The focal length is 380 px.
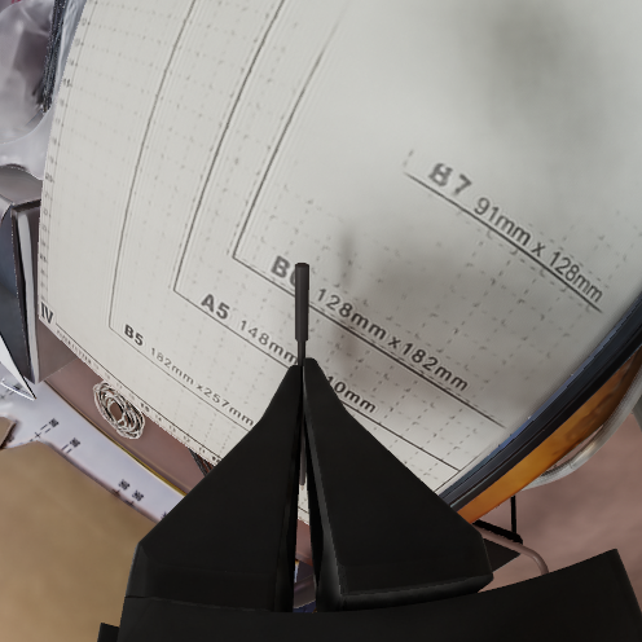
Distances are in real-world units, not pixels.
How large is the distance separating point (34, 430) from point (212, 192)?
320 millimetres

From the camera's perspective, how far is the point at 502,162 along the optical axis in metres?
0.091

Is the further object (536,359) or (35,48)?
(35,48)

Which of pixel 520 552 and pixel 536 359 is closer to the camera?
pixel 536 359

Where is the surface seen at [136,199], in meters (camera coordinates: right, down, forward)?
(-0.075, -0.049, 0.136)

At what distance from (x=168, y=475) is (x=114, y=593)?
12.2 cm

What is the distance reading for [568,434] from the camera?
0.165 meters

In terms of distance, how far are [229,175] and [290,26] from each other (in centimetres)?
5.4

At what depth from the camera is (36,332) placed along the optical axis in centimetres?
21.6

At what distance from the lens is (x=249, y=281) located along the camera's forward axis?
13.4 centimetres

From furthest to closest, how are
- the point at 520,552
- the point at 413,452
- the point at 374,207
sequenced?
1. the point at 520,552
2. the point at 413,452
3. the point at 374,207

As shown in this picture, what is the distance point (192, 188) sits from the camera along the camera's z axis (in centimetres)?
12.6

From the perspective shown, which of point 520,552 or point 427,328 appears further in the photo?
point 520,552

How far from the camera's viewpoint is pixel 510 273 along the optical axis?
0.339 ft

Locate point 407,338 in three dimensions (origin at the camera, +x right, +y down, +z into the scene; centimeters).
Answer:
(2.8, 0.6, 12.4)

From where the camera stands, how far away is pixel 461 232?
0.104 metres

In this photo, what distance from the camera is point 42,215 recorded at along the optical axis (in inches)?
6.42

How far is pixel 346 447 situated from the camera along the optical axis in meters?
0.063

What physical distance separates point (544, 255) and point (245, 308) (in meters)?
0.104

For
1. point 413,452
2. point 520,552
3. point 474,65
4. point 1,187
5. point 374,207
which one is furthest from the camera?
point 520,552

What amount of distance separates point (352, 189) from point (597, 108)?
0.078 meters

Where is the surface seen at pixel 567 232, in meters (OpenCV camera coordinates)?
(0.071, -0.025, 0.092)

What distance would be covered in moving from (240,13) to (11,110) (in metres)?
0.180
